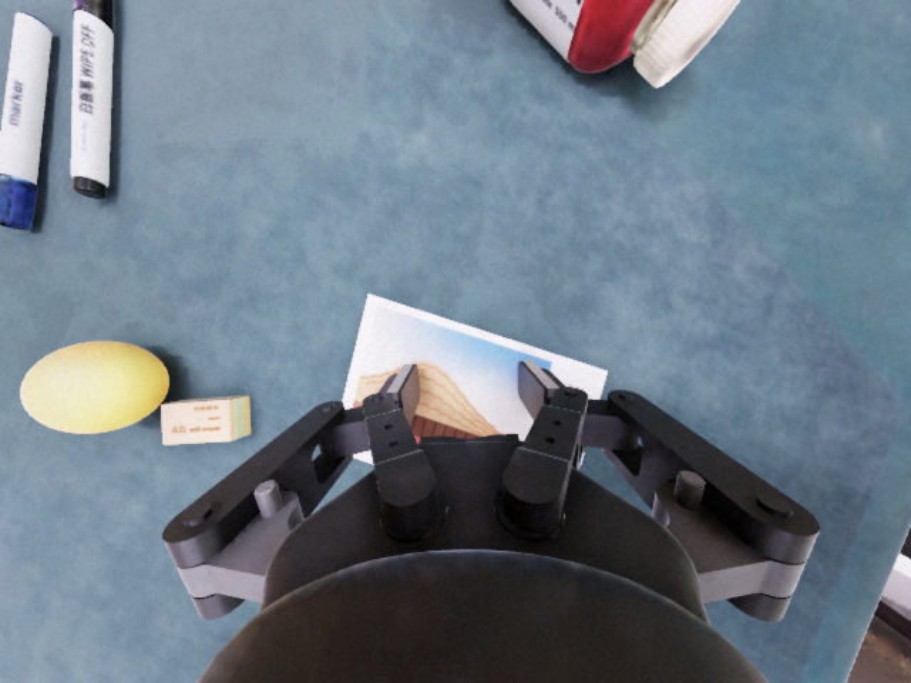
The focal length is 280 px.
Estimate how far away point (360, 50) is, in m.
0.174
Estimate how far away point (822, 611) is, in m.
0.145
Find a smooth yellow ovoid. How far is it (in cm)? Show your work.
Location: (86, 404)
Edges: (94, 341), (94, 432)
Size in the image = 432 − 341 = 91 px
Real size ≈ 4.7 cm
Distance = focal length × real size / size in the image = 280 × 4.7 / 91 = 14.5 cm
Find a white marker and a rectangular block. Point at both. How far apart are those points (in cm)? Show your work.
White marker: pixel (19, 133), depth ≈ 17.7 cm
Rectangular block: pixel (188, 424), depth ≈ 15.9 cm
Offset in the image plane ≈ 22.0 cm
Depth offset = 17.7 − 15.9 = 1.8 cm
Straight-line distance = √(offset in the image plane² + depth offset²) = √(22.0² + 1.8²) = 22.1 cm
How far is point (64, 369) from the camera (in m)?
0.134
